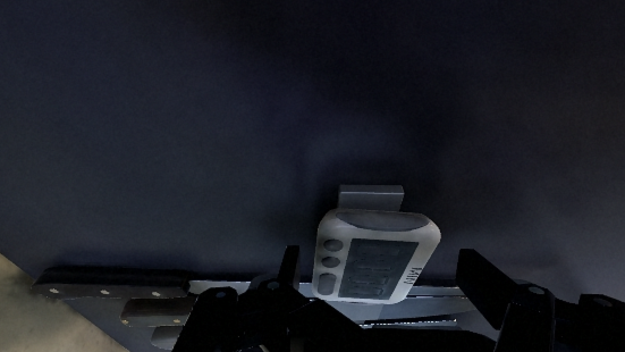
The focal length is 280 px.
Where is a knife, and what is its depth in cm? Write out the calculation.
Location: (76, 276)
Opposite edges: (140, 268), (140, 298)
Apparent size = 298 − 268 = 30 px
True size ≈ 2.3 cm
Distance from the camera = focal length × true size / apparent size = 280 × 2.3 / 30 = 21.5 cm
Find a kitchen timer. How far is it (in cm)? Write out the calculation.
Location: (343, 265)
Opposite edges: (315, 254), (427, 261)
Apparent size = √((427 − 315)² + (261 − 254)²) = 112 px
True size ≈ 6.1 cm
Distance from the camera = focal length × true size / apparent size = 280 × 6.1 / 112 = 15.2 cm
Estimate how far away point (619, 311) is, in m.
0.094
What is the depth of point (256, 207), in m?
0.164
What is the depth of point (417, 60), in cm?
10.8
